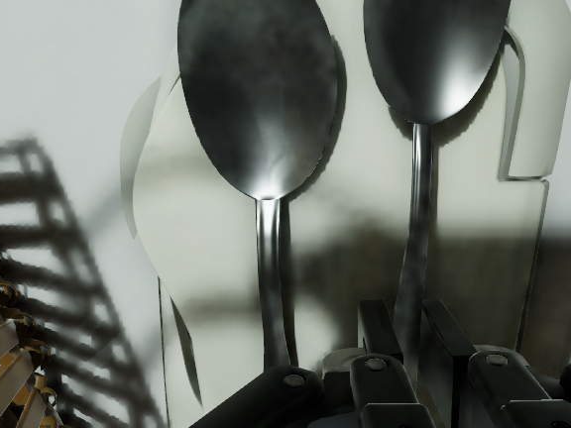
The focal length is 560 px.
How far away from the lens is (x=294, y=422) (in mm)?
112

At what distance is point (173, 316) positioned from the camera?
197 millimetres

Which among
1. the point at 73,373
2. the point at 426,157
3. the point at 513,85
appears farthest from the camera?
the point at 73,373

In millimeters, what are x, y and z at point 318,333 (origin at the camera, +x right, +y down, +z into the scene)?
(11, 41, 189)

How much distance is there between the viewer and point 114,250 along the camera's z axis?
0.632ft

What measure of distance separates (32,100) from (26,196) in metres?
0.033

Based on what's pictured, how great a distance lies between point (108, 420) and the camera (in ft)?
0.712

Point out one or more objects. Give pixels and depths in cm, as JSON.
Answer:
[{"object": "spoon", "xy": [264, 91], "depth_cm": 15.9}]

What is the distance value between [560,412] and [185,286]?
0.124 meters

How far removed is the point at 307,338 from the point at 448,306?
0.048 metres

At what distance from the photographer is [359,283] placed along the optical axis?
0.594ft

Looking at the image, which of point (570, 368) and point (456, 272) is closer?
point (570, 368)

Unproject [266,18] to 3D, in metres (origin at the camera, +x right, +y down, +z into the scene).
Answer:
(-0.005, -0.050, 0.142)

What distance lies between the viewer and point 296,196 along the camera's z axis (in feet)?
0.566

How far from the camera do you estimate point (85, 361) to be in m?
0.209

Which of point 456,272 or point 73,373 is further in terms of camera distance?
point 73,373

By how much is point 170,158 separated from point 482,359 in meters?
0.107

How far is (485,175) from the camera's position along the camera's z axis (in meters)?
0.164
